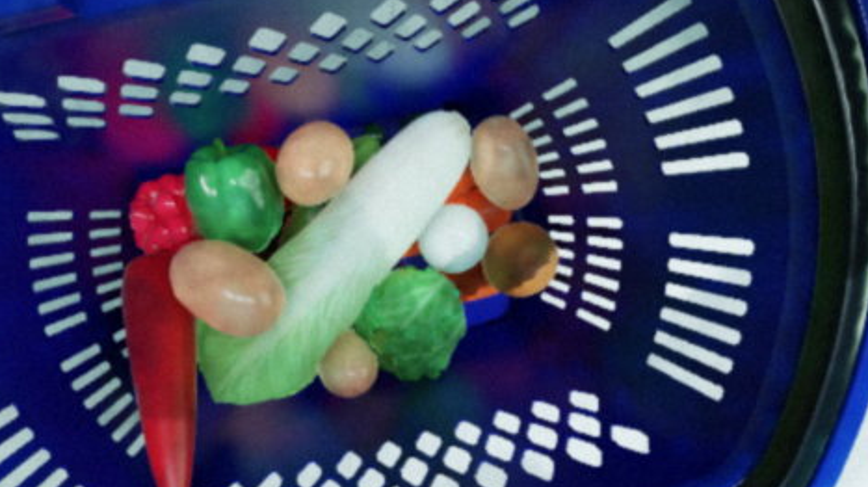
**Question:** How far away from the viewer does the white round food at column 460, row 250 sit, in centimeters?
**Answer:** 41.6

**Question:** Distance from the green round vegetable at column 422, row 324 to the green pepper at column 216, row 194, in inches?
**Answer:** 7.1

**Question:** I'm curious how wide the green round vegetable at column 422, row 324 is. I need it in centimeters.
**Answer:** 8.2

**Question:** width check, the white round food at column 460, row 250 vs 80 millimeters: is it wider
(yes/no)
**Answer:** No.

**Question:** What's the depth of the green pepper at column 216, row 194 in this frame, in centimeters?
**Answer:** 36.2

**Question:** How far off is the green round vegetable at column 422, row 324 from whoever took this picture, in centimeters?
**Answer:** 39.7

